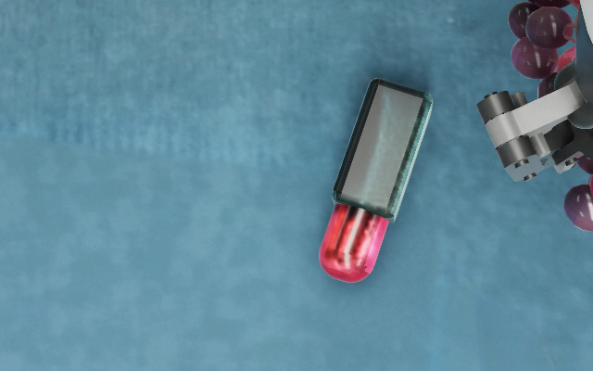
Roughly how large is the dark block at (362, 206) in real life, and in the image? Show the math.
Real span ≈ 10.9 cm
Edge pixels: (338, 279), (404, 85)
Span in the image = √((404 − 338)² + (279 − 85)²) = 205 px
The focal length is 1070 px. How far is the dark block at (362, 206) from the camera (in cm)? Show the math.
Distance from the camera = focal length × real span ÷ span in the image = 1070 × 10.9 ÷ 205 = 56.9 cm
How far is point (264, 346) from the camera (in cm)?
59.0
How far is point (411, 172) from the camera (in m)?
0.601
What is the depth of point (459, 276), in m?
0.589
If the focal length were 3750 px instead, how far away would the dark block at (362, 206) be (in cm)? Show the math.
Distance from the camera = focal length × real span ÷ span in the image = 3750 × 10.9 ÷ 205 = 199.4 cm
